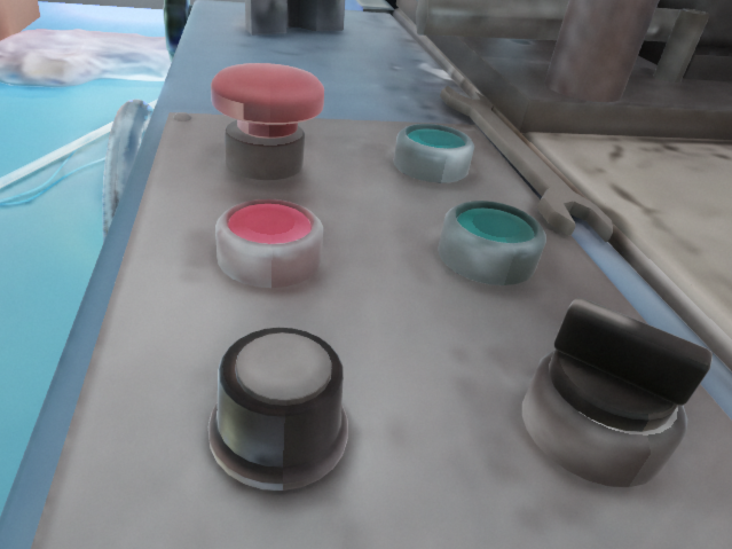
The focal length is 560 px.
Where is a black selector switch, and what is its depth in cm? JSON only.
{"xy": [636, 358], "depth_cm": 10.5}
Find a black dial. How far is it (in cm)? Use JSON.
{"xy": [276, 440], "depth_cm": 9.6}
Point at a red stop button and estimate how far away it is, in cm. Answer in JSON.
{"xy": [250, 95], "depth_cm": 18.2}
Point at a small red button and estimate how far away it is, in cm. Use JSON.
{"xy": [269, 217], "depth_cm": 15.9}
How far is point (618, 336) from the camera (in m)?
0.10
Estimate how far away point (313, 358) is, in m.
0.10
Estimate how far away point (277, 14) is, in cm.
38.2
